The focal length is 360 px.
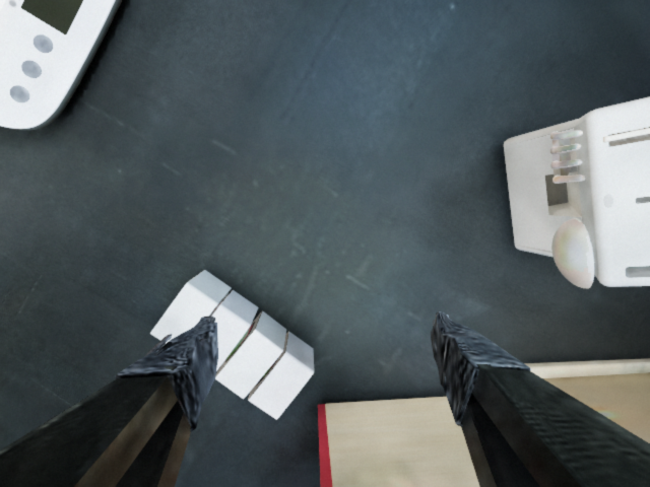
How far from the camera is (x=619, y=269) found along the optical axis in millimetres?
140

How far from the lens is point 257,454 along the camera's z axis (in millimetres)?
254

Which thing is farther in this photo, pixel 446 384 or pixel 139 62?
pixel 139 62

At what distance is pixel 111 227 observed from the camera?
0.231m

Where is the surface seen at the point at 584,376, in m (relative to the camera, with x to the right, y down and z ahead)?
(0.177, 0.091, 0.248)

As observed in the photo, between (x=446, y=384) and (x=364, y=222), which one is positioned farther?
(x=364, y=222)

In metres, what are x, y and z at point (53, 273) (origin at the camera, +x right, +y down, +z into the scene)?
(-0.175, 0.019, 0.233)

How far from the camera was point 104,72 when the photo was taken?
0.722ft

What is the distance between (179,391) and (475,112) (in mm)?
231

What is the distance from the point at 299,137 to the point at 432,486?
20.2 cm

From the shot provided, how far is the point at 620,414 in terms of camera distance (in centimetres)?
20.5

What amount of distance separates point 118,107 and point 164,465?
0.700ft

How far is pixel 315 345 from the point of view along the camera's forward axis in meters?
0.247

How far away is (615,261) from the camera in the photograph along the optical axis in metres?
0.140

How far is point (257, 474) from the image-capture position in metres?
0.256

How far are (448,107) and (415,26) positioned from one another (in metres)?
0.053
